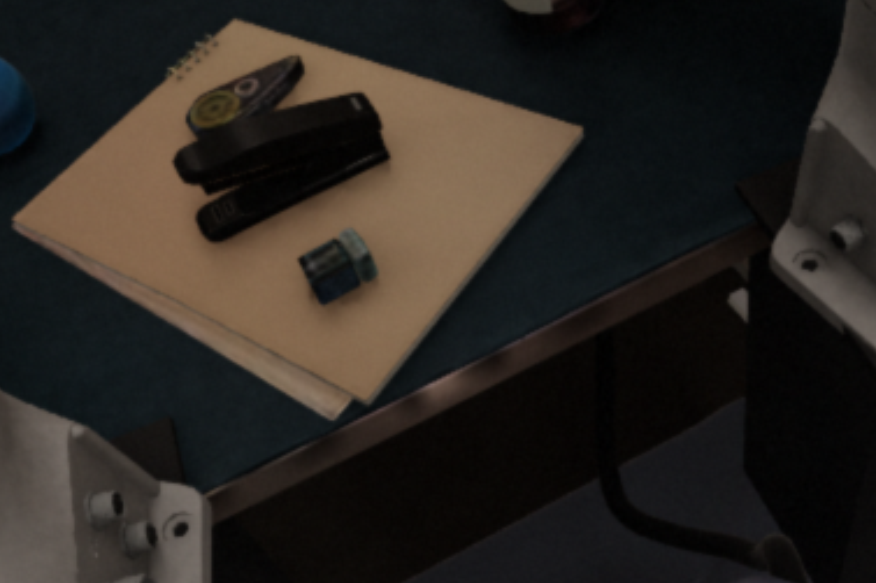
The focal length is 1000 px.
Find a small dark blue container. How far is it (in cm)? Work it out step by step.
Pixel: (317, 263)
Edges: (317, 248), (341, 294)
Size in the image = sqrt((341 - 317)^2 + (294 - 248)^2) = 52 px
Physical size ≈ 2.9 cm
Depth = focal length * physical size / size in the image = 1000 * 2.9 / 52 = 55.8 cm
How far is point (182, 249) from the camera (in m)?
0.599
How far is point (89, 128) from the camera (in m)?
0.694
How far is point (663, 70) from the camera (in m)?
0.620
